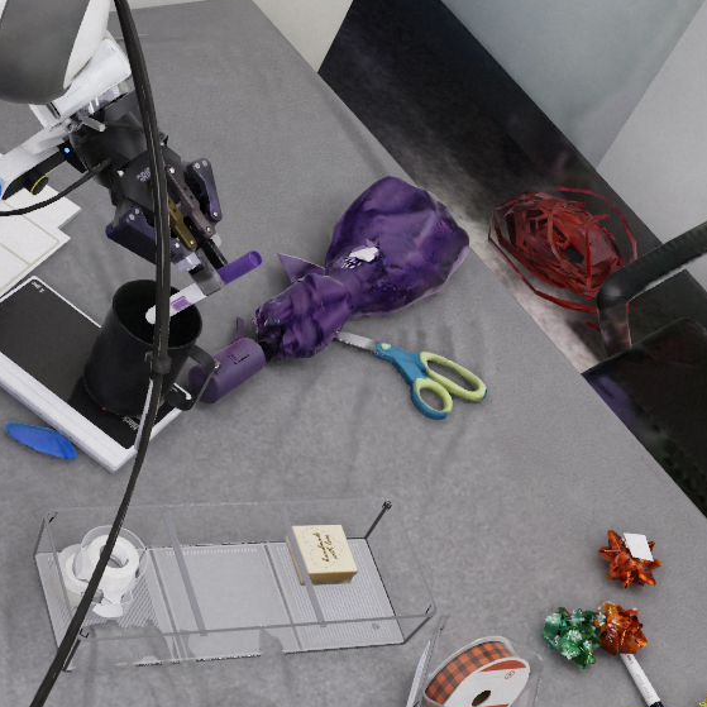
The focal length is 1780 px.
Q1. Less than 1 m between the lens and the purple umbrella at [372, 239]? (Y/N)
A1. N

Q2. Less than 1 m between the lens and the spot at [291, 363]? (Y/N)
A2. N

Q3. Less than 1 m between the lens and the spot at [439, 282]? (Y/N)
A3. N

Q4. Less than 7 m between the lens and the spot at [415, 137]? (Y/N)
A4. Y

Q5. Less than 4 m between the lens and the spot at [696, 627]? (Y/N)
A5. Y

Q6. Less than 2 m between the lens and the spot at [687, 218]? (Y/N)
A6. N

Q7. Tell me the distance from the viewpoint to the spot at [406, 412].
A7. 1.80 m

